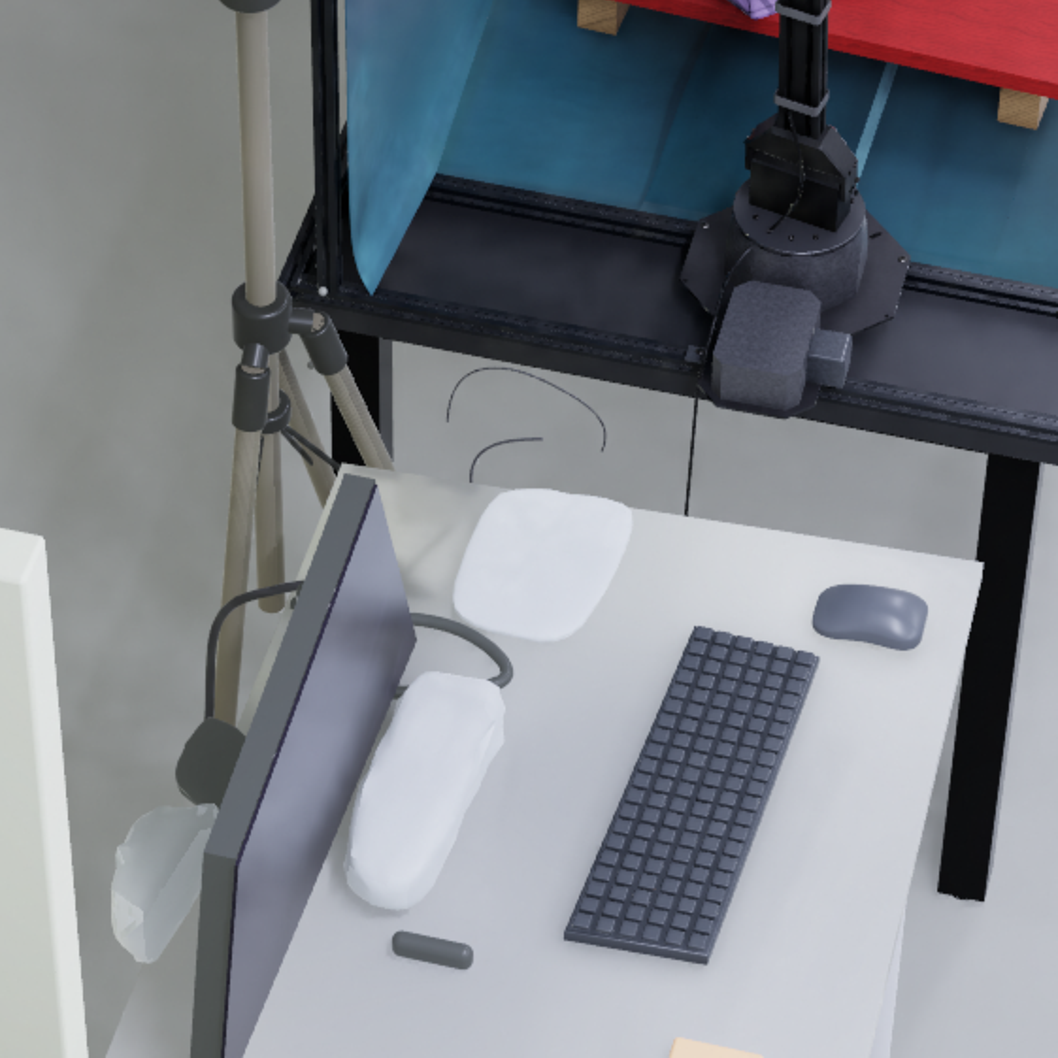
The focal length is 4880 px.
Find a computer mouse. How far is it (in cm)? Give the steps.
Pixel: (906, 632)
Opposite edges: (816, 605), (925, 624)
Size in pixels = √((925 − 816)² + (624 − 605)²) = 111 px
Real size ≈ 9.9 cm
Distance from the camera = focal length × real size ÷ size in pixels = 4880 × 9.9 ÷ 111 = 435.2 cm
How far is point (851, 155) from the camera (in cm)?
446.8
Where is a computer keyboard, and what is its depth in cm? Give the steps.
Pixel: (700, 857)
Opposite edges: (630, 775), (759, 823)
Size in pixels = √((759 − 630)² + (823 − 775)²) = 138 px
Real size ≈ 12.0 cm
Distance from the camera = focal length × real size ÷ size in pixels = 4880 × 12.0 ÷ 138 = 424.3 cm
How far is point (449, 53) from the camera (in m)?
4.791
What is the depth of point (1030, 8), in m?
4.779
